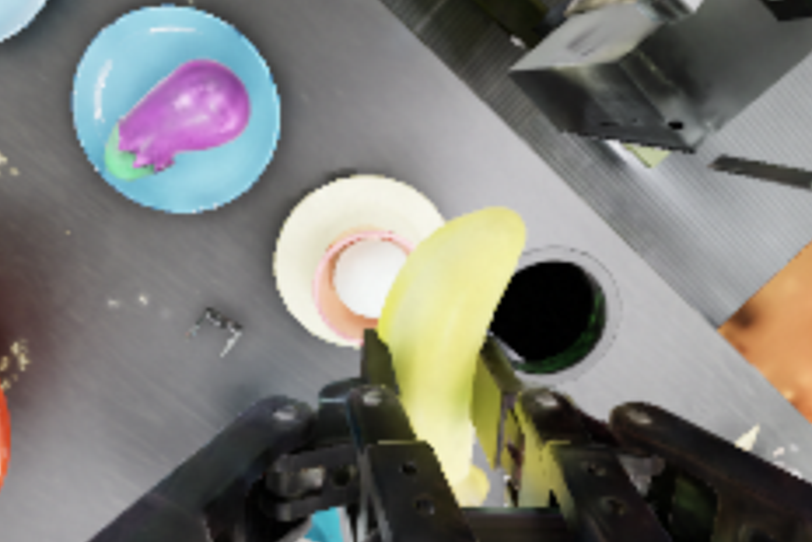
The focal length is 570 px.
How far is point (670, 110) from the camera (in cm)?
51.9
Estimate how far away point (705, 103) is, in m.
0.520
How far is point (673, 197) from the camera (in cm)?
111.9
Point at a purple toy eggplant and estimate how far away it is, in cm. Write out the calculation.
Position in the image: (148, 131)
Edges: (105, 153), (244, 84)
Apparent size = √((244 - 105)² + (153 - 84)²) = 155 px
Real size ≈ 7.3 cm
Depth = focal length × real size / apparent size = 570 × 7.3 / 155 = 26.8 cm
